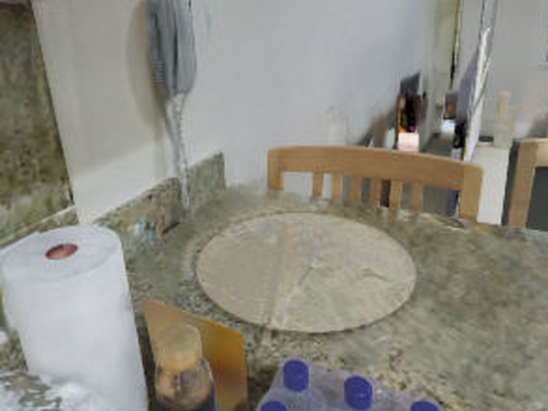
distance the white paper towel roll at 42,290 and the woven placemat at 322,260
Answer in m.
It's about 0.479 m.

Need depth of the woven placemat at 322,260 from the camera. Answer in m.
Around 0.821 m.

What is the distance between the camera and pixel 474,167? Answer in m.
Somewhere near 0.984 m.

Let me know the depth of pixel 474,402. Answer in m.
Around 0.561 m.

